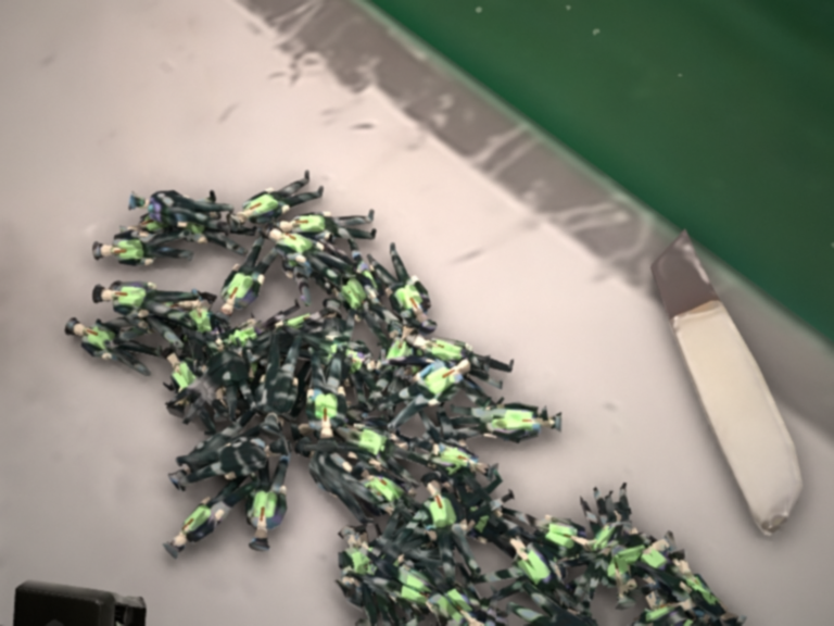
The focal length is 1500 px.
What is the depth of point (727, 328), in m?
0.48
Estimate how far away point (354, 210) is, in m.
0.53
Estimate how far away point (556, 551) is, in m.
0.45
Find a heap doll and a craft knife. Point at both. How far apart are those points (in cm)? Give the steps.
Heap doll: pixel (115, 323), depth ≈ 50.5 cm
Craft knife: pixel (730, 411), depth ≈ 46.5 cm
Offset in the image plane ≈ 20.0 cm
Depth offset = 50.5 - 46.5 = 4.0 cm
Total distance = sqrt(offset in the image plane^2 + depth offset^2) = sqrt(20.0^2 + 4.0^2) = 20.4 cm
